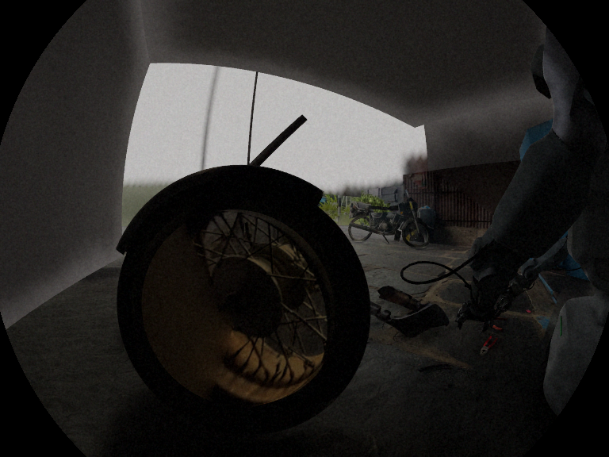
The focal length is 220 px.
Prompt: What distance separates pixel (542, 226) from the camera in cm? Answer in a sentence.
Response: The camera sees pixel (542, 226) at a depth of 15.1cm.

Prompt: please estimate depth for pixel (455, 423)
Measure in cm. Answer in a sentence.
Response: Looking through the camera, pixel (455, 423) is about 29.5cm away.

Prompt: What depth does the camera see pixel (304, 255) at in cm? Answer in a sentence.
Response: Pixel (304, 255) is at a depth of 46.9cm.

Prompt: Is it more than 80cm from the camera to pixel (243, 263)?
Response: nope

Prompt: checking depth order, pixel (164, 264) or pixel (450, 370) nearer the camera? Answer in a sentence.
Response: Comparing pixel (164, 264) with pixel (450, 370), the nearer to the camera is pixel (164, 264).

Prompt: Looking at this photo, what's the depth of pixel (130, 281) in cm? Answer in a sentence.
Response: The estimated depth of pixel (130, 281) from the camera is 38.5cm.

Prompt: Please compute the straight-line distance between pixel (243, 263) and pixel (542, 226). Measure in cm. Answer in a sentence.
Response: The vector from pixel (243, 263) to pixel (542, 226) has a length of 51.6cm.

